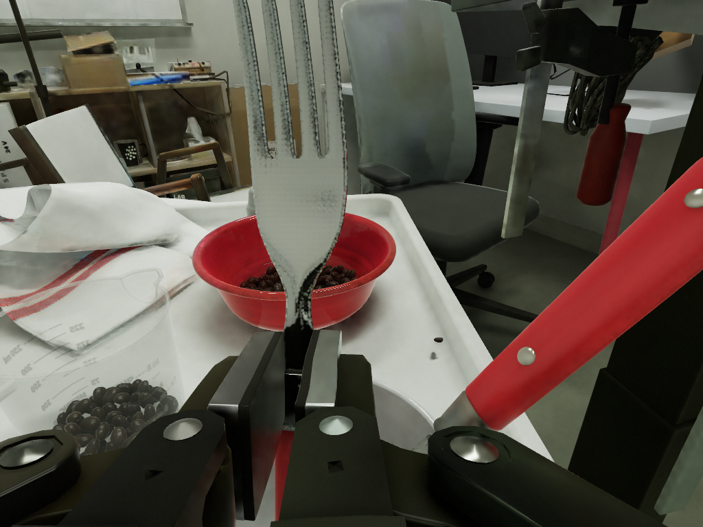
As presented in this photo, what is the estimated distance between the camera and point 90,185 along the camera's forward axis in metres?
0.497

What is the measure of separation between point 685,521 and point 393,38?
1.484m

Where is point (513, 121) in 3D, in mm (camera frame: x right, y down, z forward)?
(546, -479, 1419)

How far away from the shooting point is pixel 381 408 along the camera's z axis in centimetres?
14.6

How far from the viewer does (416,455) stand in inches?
2.44

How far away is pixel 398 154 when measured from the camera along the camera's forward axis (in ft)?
4.714

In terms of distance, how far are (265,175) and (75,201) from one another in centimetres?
33.5

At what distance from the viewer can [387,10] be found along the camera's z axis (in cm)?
134.3

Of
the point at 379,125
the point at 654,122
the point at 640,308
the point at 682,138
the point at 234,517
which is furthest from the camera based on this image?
the point at 379,125

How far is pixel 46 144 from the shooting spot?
119.2cm

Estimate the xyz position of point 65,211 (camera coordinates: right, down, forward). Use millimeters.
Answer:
(-236, -43, 348)

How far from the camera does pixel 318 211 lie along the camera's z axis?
0.098 meters

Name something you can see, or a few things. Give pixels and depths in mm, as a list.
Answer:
- fork (305, 184): 98 mm

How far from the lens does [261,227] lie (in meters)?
0.100

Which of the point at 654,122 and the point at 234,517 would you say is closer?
the point at 234,517

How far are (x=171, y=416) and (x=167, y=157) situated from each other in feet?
5.637

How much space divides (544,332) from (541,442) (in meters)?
0.131

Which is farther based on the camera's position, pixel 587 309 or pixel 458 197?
pixel 458 197
